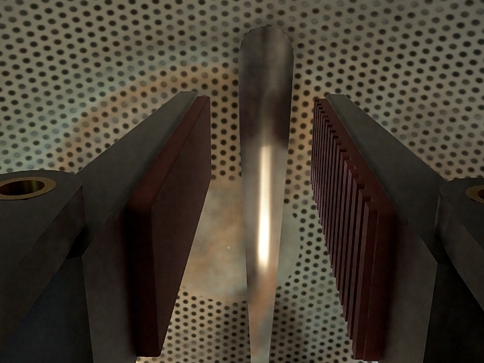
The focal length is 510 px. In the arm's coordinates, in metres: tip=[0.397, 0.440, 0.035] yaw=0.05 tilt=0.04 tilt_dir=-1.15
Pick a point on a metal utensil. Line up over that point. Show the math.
Metal utensil: pixel (273, 57)
Where the gripper would land: (260, 117)
Error right in the image ≈ 0.003 m
Error up in the image ≈ 0.017 m
Image right, in the arm's axes = (cos(yaw), sin(yaw)) = (cos(0.05), sin(0.05)) = (0.999, 0.050)
Image up, in the arm's axes = (-sin(yaw), cos(yaw)) = (-0.050, 0.999)
Move = error right · image right + error up · image up = 0.003 · (0.999, 0.050) + 0.017 · (-0.050, 0.999) = (0.002, 0.017) m
New position = tip + move = (0.397, 0.440) + (0.002, 0.017) = (0.399, 0.457) m
Length of the move = √(0.002² + 0.017²) = 0.017 m
Already lined up (within 0.02 m)? 0.017 < 0.02, so yes
